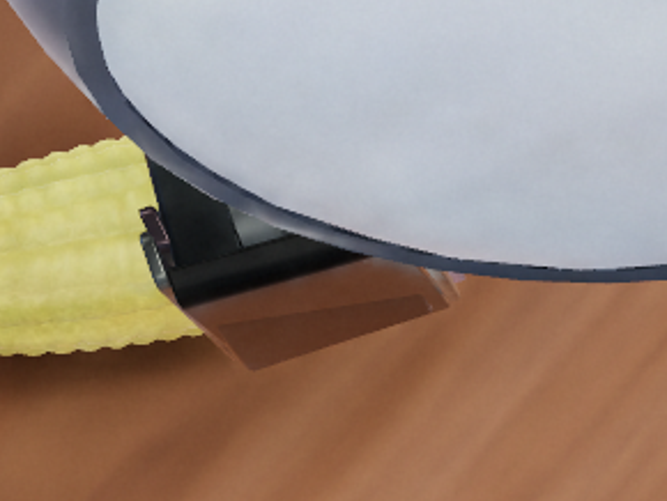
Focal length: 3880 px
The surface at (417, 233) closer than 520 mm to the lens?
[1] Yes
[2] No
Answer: 1
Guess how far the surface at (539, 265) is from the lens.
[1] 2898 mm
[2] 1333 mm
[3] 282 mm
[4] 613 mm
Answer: 3
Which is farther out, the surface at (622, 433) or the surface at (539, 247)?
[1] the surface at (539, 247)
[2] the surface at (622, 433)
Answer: 2
